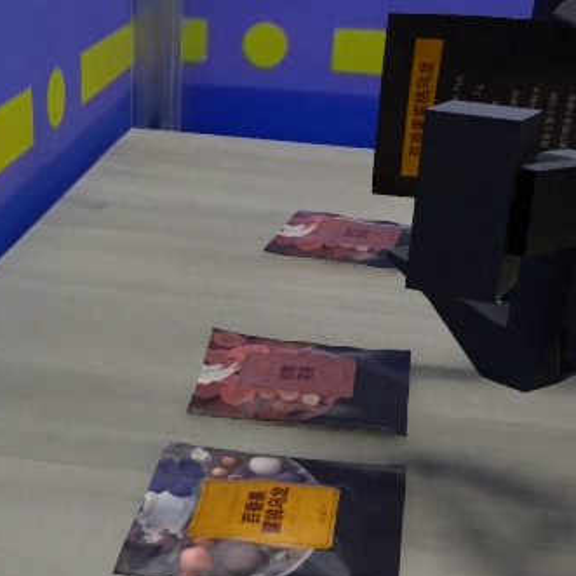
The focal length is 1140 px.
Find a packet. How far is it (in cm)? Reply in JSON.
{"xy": [260, 535], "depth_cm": 38.7}
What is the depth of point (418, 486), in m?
0.429
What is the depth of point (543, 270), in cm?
33.1
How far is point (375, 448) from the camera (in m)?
0.454
